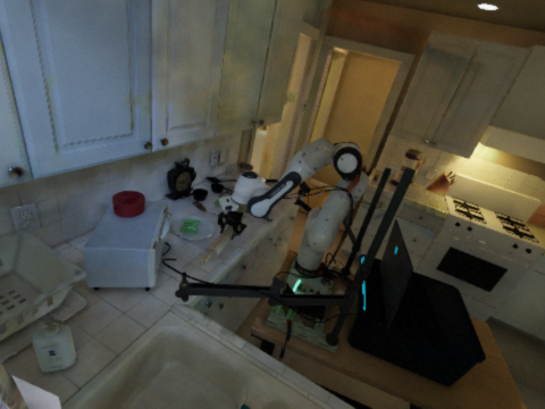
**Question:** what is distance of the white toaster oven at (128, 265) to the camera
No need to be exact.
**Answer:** Around 1.00 m.

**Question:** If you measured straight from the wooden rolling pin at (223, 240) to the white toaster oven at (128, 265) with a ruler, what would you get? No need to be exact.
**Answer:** That's roughly 0.40 m.

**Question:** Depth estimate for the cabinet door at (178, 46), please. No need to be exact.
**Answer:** 0.97 m.

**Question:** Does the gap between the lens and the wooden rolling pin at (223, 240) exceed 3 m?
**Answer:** no

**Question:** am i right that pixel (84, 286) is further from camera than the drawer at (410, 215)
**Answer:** no

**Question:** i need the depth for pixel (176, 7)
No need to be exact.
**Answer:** That's 0.91 m.

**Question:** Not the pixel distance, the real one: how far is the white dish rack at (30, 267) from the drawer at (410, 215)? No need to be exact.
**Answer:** About 2.70 m, straight-line.

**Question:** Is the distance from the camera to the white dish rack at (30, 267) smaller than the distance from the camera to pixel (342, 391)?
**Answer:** yes

